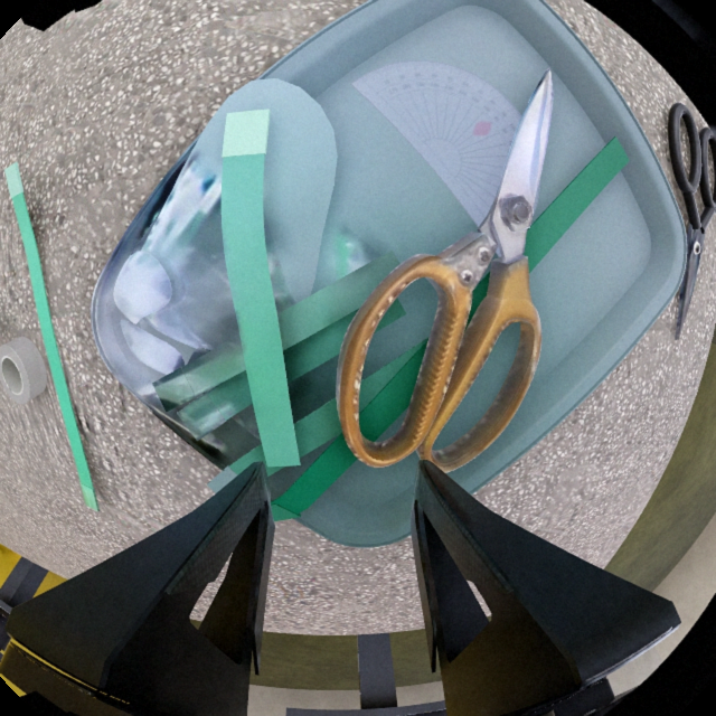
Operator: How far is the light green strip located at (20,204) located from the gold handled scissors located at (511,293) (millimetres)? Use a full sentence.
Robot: As the crow flies, the light green strip located at (20,204) to the gold handled scissors located at (511,293) is 257 mm.
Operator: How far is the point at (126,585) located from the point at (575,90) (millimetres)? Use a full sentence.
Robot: As the crow flies, the point at (126,585) to the point at (575,90) is 232 mm.
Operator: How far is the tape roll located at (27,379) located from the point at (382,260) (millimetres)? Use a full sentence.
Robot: As the crow flies, the tape roll located at (27,379) to the point at (382,260) is 217 mm.
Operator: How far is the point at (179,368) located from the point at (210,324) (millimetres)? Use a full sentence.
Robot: As the crow flies, the point at (179,368) to the point at (210,324) is 25 mm.
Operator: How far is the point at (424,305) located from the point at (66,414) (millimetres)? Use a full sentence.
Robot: As the crow flies, the point at (424,305) to the point at (66,414) is 227 mm.
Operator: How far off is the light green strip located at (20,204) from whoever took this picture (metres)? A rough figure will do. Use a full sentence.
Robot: Along the camera's viewing axis, the light green strip located at (20,204) is 0.10 m out.
